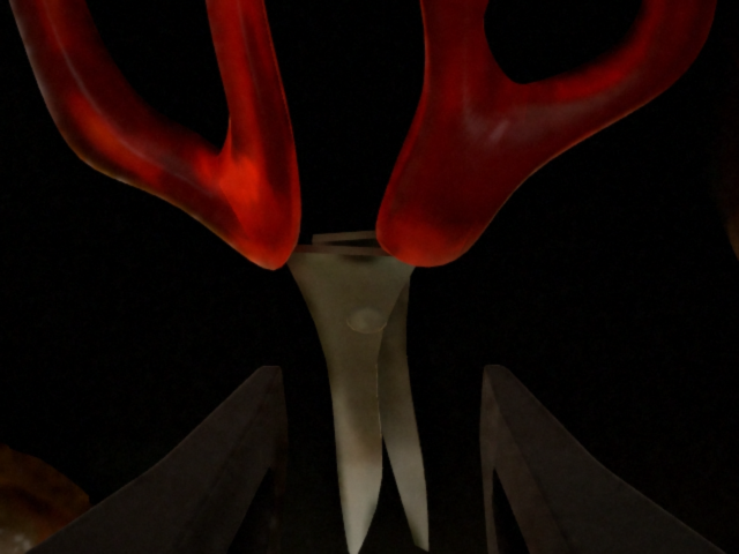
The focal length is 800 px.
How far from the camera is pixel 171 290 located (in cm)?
12.9

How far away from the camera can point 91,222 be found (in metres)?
0.119

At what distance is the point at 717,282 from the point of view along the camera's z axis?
126 millimetres

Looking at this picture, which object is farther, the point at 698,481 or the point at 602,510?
the point at 698,481

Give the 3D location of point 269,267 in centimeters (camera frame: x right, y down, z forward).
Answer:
(-1.4, -0.1, 11.2)

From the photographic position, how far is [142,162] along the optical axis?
0.327 ft

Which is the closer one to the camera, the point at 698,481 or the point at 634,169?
the point at 634,169

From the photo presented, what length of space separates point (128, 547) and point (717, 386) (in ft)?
0.374

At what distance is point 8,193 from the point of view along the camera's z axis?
0.379ft

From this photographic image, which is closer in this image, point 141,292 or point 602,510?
point 602,510

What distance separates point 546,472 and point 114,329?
85 millimetres

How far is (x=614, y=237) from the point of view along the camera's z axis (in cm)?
11.9

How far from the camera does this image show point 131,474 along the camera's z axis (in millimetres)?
169

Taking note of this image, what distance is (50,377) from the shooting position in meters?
0.146

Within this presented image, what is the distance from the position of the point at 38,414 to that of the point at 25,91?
74mm

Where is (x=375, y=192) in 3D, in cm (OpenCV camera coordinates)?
(0.1, -1.2, 11.4)

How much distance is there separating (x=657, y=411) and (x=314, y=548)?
88mm
